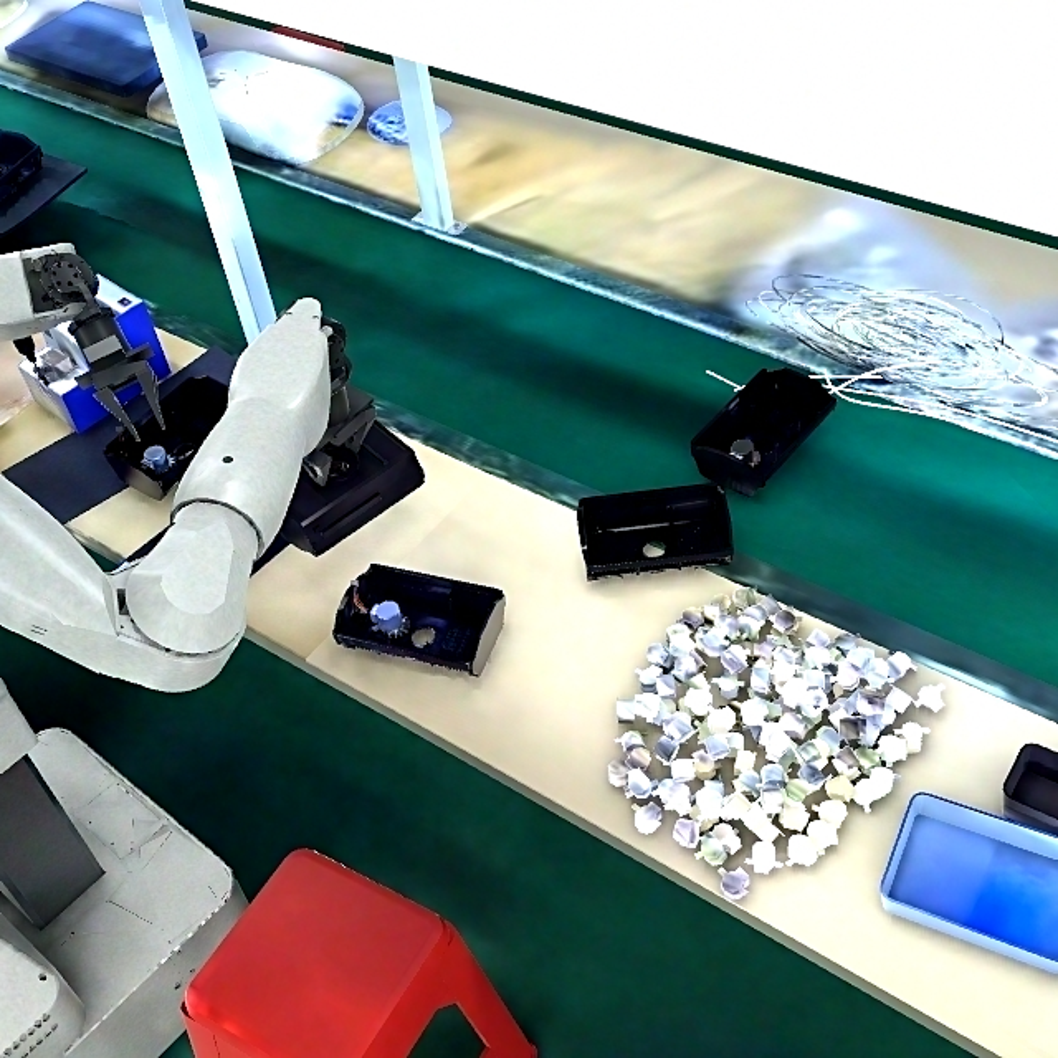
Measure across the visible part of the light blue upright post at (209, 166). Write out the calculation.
Actual size ≈ 5.5 cm
Opposite edges: (193, 172), (231, 160)
Size in pixels = sqrt((231 - 193)^2 + (172 - 160)^2) = 40 px
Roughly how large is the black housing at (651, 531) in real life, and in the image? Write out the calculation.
Actual size ≈ 18.7 cm
Opposite edges: (580, 540), (732, 522)
Size in pixels = sqrt((732 - 580)^2 + (540 - 522)^2) = 153 px
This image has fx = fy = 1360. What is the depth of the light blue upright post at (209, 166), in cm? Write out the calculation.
Depth = focal length * actual size / size in pixels = 1360 * 5.5 / 40 = 187.0 cm
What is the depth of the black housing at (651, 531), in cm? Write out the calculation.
Depth = focal length * actual size / size in pixels = 1360 * 18.7 / 153 = 166.2 cm
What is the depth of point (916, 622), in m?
1.63
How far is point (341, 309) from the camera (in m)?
2.18
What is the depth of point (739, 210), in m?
2.25
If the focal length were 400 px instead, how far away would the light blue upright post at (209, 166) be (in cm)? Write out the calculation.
Depth = focal length * actual size / size in pixels = 400 * 5.5 / 40 = 55.0 cm
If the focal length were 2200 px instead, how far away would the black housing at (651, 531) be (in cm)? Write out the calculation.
Depth = focal length * actual size / size in pixels = 2200 * 18.7 / 153 = 268.9 cm
